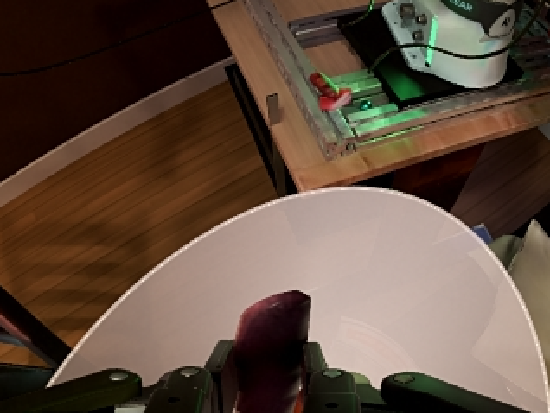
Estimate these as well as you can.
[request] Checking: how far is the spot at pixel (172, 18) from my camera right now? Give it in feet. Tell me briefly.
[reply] About 4.5 ft from the camera.
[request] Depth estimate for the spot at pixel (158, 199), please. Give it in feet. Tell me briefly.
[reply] It's roughly 4.8 ft from the lens.
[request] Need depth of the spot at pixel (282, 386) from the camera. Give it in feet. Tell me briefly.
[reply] The depth is 0.5 ft.
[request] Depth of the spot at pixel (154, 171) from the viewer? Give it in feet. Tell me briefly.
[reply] Approximately 5.0 ft.
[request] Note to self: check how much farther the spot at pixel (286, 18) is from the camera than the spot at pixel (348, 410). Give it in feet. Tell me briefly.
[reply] Roughly 2.2 ft.
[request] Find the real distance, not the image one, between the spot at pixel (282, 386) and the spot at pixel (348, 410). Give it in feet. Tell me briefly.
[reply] Somewhere around 0.3 ft.
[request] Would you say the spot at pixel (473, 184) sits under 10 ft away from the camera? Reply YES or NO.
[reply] YES
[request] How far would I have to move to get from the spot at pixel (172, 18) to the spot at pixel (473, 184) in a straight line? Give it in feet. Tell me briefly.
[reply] Roughly 3.8 ft.
